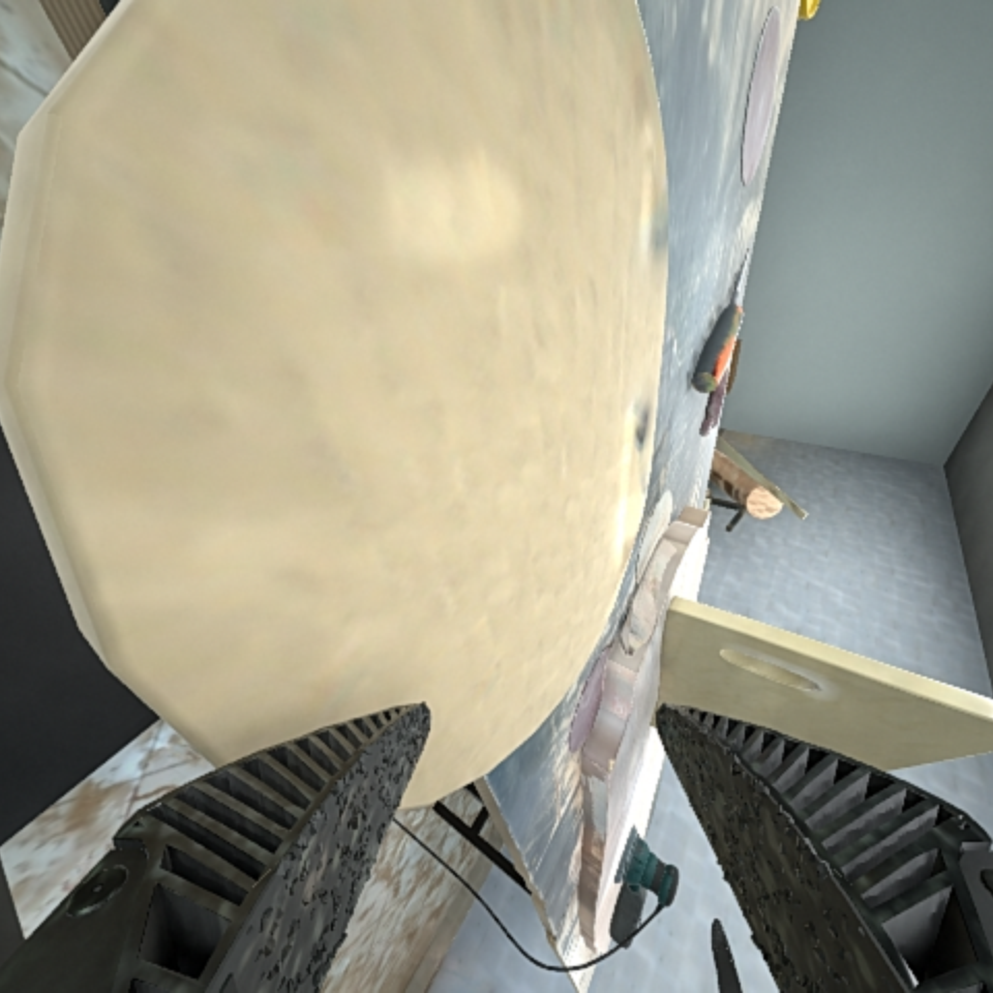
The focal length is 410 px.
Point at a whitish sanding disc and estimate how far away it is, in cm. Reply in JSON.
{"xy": [646, 545], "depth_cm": 47.5}
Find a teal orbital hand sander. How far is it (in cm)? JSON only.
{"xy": [642, 867], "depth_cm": 93.4}
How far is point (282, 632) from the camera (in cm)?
9.2
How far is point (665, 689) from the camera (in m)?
0.594
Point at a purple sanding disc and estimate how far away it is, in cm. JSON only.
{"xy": [596, 679], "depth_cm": 44.1}
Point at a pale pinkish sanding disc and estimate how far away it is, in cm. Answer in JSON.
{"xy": [751, 154], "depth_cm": 41.7}
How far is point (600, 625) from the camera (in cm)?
32.1
